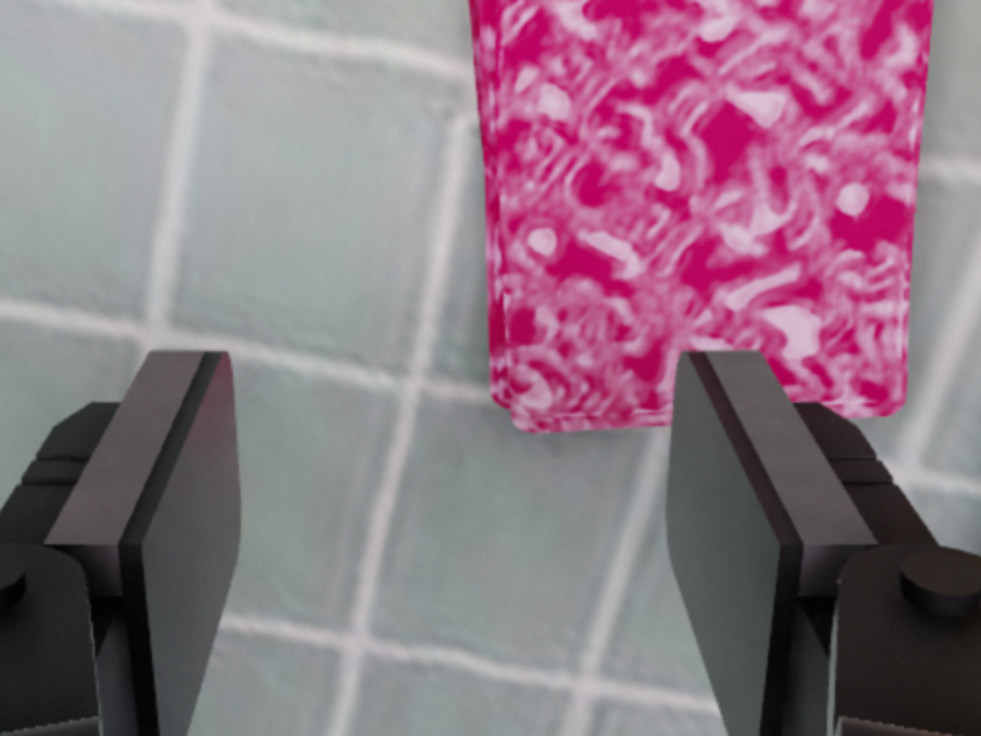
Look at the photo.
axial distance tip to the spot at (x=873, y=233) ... 0.07 m
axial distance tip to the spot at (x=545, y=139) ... 0.07 m
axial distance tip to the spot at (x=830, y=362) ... 0.07 m
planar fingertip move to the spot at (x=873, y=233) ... Right by 0.06 m, then up by 0.00 m
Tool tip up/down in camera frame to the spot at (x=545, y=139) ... Up
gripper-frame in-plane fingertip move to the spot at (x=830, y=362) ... Right by 0.05 m, then down by 0.02 m
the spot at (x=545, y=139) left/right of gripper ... Right
